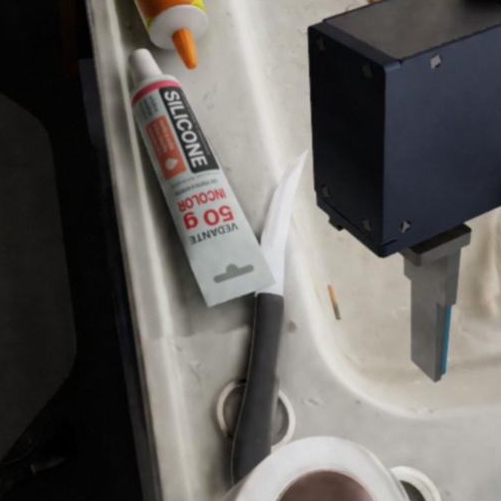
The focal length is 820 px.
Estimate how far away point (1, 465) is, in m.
0.965
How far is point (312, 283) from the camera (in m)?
0.530
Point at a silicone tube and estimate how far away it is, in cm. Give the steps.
Pixel: (175, 136)
Edge pixels: (152, 81), (242, 296)
Apparent size = √((242 - 152)² + (296 - 81)²) = 233 px
True size ≈ 12.9 cm
Depth = focal length × true size / apparent size = 820 × 12.9 / 233 = 45.4 cm
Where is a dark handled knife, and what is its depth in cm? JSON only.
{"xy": [268, 363], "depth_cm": 41.7}
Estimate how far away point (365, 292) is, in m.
0.585
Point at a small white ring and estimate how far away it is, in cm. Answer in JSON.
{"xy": [406, 476], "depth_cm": 40.0}
